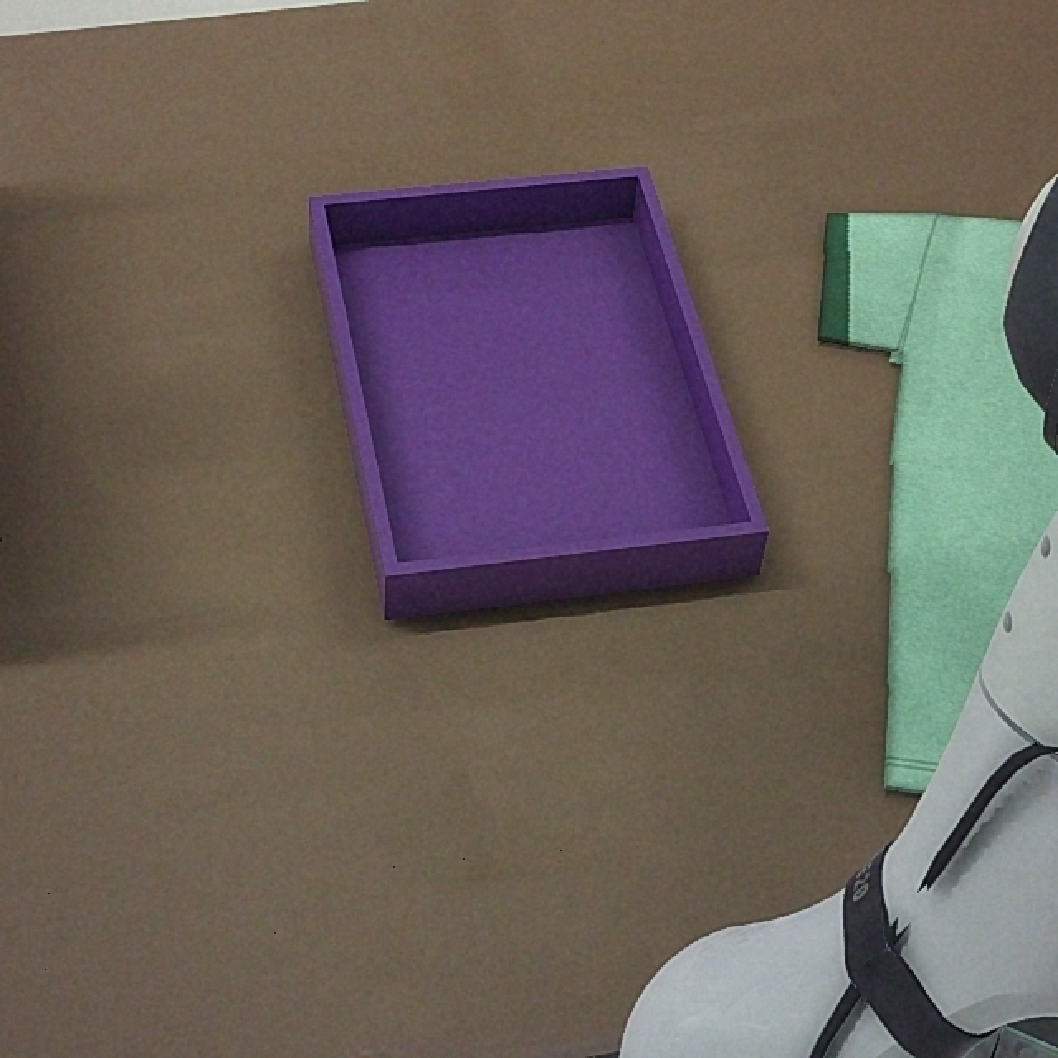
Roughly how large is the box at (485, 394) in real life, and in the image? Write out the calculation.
Actual size: about 21.8 cm
Opposite edges: (345, 422), (708, 351)
Size in pixels = sqrt((708 - 345)^2 + (422 - 351)^2) = 370 px
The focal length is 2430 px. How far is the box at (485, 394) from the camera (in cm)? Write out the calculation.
Distance = focal length * actual size / size in pixels = 2430 * 21.8 / 370 = 143.2 cm
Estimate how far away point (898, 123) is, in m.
1.618
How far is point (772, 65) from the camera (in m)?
1.649
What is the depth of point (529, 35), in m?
1.655
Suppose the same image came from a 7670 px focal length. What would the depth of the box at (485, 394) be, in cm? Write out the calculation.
Distance = focal length * actual size / size in pixels = 7670 * 21.8 / 370 = 451.9 cm
